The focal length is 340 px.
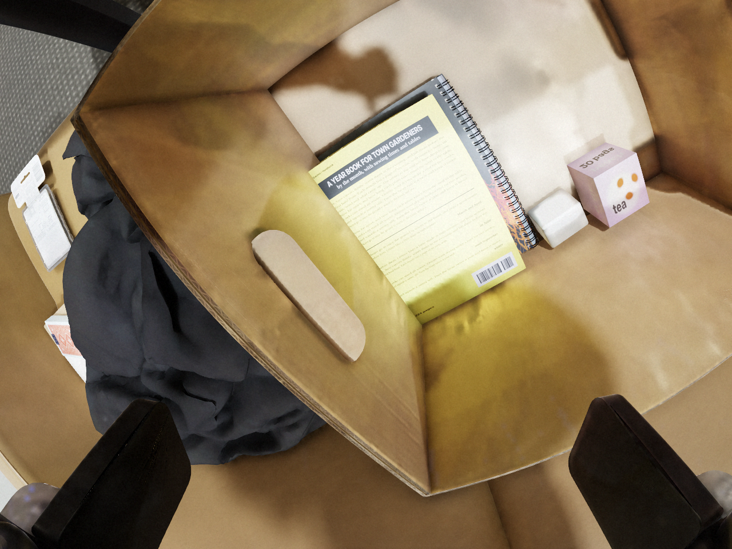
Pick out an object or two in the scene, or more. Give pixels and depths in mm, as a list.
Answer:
- yellow book (389, 209): 328 mm
- blister pack (48, 223): 359 mm
- small white block (559, 215): 314 mm

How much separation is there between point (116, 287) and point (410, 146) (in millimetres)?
324

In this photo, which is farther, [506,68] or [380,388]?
[506,68]

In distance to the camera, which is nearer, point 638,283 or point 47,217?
point 638,283

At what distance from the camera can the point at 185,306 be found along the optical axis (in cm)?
23.1

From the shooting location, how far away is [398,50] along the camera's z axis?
0.288 meters

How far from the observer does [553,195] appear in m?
0.336

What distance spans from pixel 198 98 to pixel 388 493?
327 millimetres

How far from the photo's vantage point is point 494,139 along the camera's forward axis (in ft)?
1.061

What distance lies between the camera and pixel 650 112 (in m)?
0.271

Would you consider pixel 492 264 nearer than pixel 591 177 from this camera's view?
No

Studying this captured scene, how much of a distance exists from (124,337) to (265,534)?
247mm

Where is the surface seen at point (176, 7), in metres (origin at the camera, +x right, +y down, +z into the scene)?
(-0.073, -0.103, 0.090)

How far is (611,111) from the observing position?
0.287m

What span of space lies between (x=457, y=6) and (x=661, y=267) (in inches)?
12.36

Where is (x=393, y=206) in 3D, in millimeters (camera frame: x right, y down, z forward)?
(27, -66, 326)

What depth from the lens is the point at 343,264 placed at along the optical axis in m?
0.285

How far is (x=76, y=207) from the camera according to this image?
1.233ft
